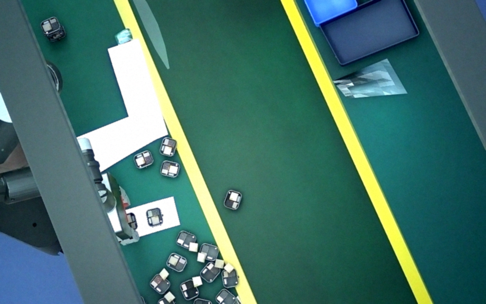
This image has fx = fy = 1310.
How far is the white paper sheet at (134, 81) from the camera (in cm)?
336.5
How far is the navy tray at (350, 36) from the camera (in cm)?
320.1
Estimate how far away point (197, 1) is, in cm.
331.8
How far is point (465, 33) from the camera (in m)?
2.002
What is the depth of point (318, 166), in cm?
320.5
